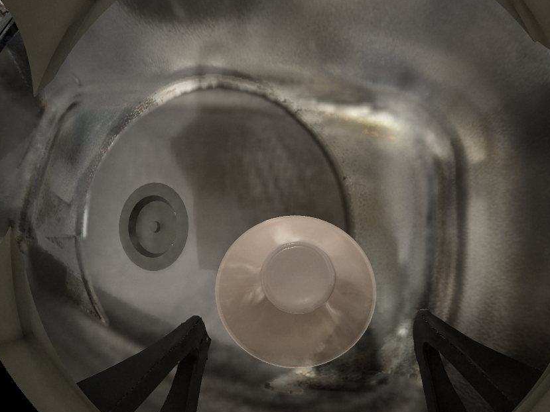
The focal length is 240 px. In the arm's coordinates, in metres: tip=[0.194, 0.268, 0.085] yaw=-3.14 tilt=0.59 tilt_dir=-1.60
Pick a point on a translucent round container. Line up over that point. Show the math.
Translucent round container: at (319, 303)
Where the gripper would land: (306, 293)
Gap right in the picture ≈ 0.009 m
Gap up in the picture ≈ -0.008 m
Picture right, in the arm's axes = (cos(yaw), sin(yaw)) = (cos(-3.14), sin(-3.14)) = (-1.000, -0.002)
Picture up, in the arm's axes = (-sin(yaw), cos(yaw)) = (0.002, -1.000)
Move = gap right × picture right + gap up × picture up = 0.009 × (-1.000, -0.002) + (-0.008) × (0.002, -1.000) = (-0.009, 0.008) m
Target = tip + move = (0.194, 0.268) + (-0.009, 0.008) = (0.185, 0.276) m
Distance to move = √((-0.009)² + 0.008²) = 0.012 m
Lined up before moving (within 0.02 m)? 0.012 < 0.02, so yes
